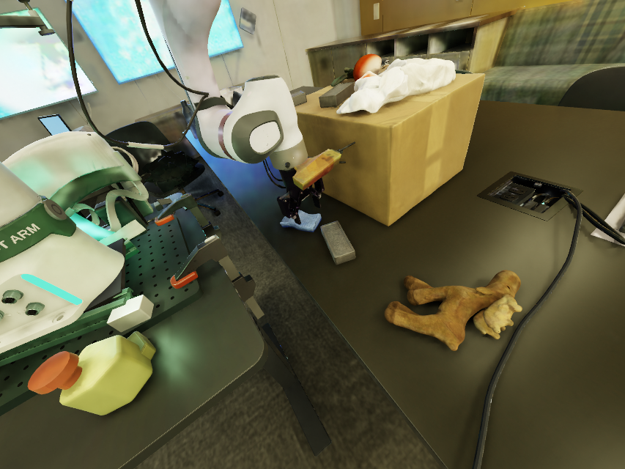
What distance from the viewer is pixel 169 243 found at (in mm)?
485

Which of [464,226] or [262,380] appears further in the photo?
[262,380]

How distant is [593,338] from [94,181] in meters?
0.902

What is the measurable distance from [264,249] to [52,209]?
4.744 feet

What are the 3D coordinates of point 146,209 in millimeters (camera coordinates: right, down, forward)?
(-443, -65, 610)

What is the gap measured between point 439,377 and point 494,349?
0.101m

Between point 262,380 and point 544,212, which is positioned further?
point 262,380

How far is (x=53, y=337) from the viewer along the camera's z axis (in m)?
0.343

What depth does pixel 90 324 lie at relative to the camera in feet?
1.149

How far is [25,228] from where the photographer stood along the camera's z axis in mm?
289

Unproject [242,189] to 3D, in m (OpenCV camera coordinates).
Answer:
(-0.294, -0.186, 0.961)

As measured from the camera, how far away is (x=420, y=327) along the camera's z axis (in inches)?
15.17

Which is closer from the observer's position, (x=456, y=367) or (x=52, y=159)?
(x=456, y=367)

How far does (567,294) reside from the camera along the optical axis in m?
0.422

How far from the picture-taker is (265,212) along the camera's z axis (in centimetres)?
80.4

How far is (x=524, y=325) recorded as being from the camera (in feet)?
1.287

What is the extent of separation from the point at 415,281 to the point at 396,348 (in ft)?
0.441
